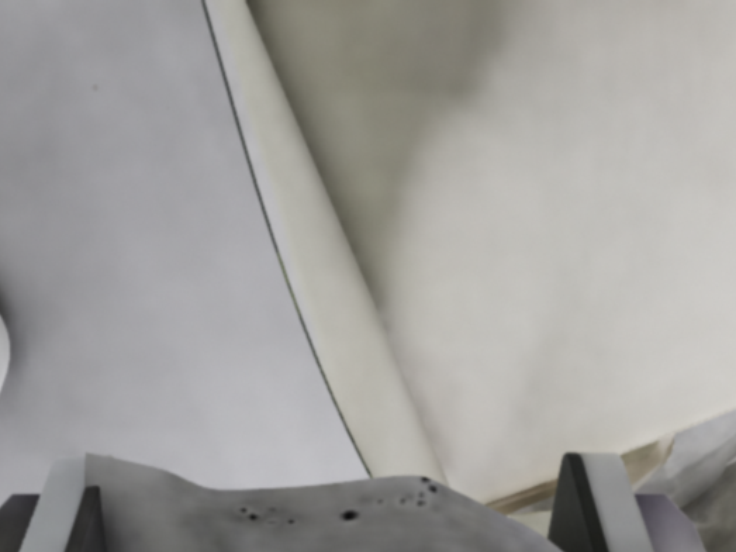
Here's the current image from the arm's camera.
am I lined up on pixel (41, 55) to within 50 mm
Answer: No.
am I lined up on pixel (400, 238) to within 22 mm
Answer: Yes.
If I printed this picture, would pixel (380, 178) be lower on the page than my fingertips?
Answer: No.
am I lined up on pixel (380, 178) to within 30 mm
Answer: Yes.
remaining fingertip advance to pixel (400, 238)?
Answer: 50 mm from the fingertips.
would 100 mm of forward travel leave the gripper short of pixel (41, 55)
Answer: Yes.
